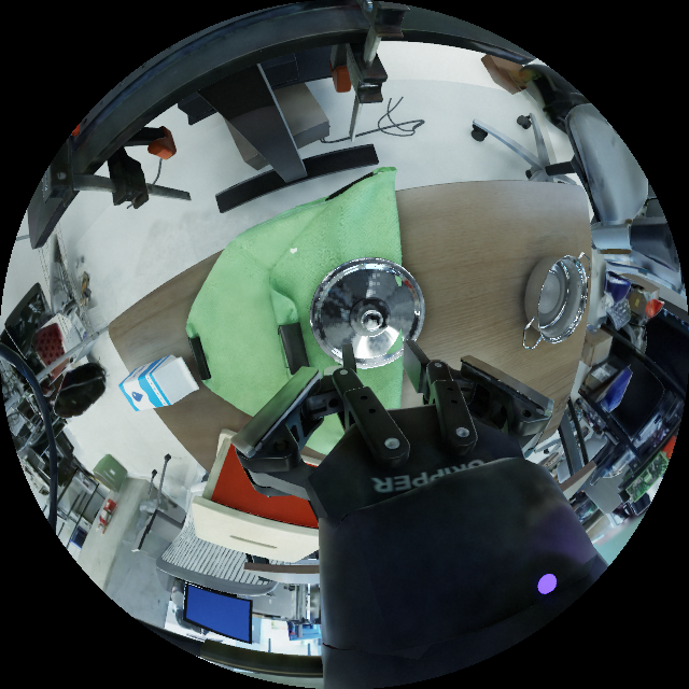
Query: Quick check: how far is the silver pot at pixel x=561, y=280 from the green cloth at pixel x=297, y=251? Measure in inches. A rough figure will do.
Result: 12 inches
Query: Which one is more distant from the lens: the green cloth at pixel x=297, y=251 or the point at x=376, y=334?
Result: The point at x=376, y=334
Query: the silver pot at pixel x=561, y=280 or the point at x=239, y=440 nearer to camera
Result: The point at x=239, y=440
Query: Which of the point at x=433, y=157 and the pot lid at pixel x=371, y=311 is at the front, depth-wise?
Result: The pot lid at pixel x=371, y=311
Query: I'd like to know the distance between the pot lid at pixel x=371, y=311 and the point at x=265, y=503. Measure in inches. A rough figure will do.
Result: 9 inches
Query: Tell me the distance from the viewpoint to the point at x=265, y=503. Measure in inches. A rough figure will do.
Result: 8 inches
